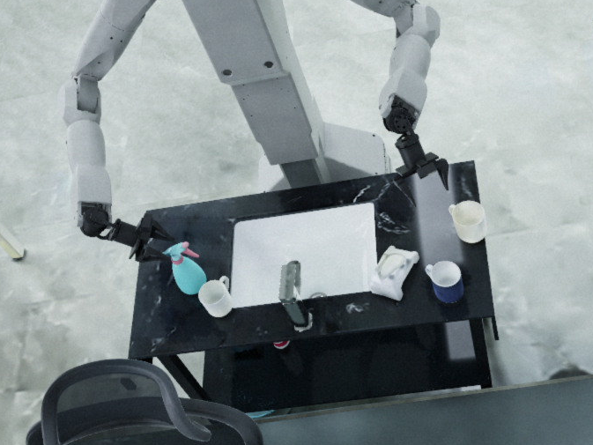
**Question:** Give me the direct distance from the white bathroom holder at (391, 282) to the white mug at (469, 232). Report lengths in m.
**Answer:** 0.25

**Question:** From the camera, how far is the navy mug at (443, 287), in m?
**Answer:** 2.28

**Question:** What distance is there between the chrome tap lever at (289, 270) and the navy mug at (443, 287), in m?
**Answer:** 0.39

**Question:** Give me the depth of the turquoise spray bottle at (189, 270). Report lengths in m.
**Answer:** 2.51

